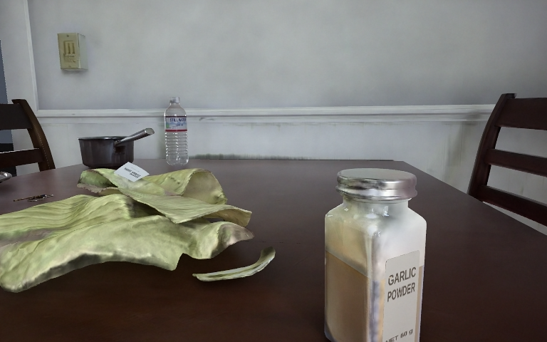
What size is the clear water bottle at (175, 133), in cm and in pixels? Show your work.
Actual size ~ 17.9 cm
Opposite edges: (174, 102), (177, 165)
Size in pixels = sqrt((177 - 174)**2 + (165 - 102)**2) = 63 px
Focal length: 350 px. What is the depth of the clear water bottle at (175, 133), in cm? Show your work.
Depth = focal length * actual size / size in pixels = 350 * 17.9 / 63 = 99.4 cm
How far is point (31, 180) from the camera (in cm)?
78.6
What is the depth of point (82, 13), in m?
1.178
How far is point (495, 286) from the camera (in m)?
0.284
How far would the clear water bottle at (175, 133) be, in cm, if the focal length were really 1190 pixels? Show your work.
Depth = focal length * actual size / size in pixels = 1190 * 17.9 / 63 = 338.1 cm
